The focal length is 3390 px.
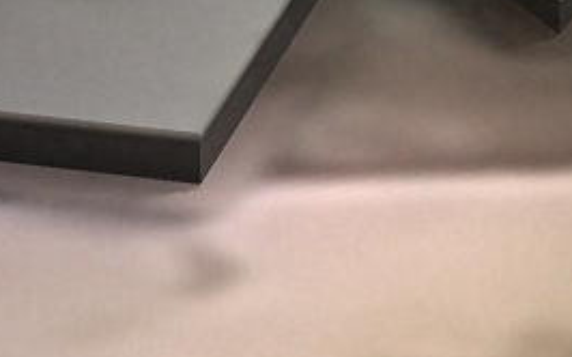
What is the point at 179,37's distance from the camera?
48.1cm

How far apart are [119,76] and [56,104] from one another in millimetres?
11

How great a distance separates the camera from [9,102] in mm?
468

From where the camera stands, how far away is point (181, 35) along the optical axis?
0.482 m

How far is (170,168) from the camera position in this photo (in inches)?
18.33

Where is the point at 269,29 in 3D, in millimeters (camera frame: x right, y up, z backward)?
(-2, 21, -484)

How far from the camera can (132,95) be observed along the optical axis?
0.469 metres

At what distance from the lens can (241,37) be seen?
0.481 m

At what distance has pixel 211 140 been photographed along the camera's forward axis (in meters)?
0.467

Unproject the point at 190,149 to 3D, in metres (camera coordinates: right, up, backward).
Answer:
(-0.013, 0.004, -0.463)

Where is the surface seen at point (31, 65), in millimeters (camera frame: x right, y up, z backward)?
(-36, 16, -476)

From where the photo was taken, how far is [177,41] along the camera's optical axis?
0.480m

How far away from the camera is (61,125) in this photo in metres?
0.466
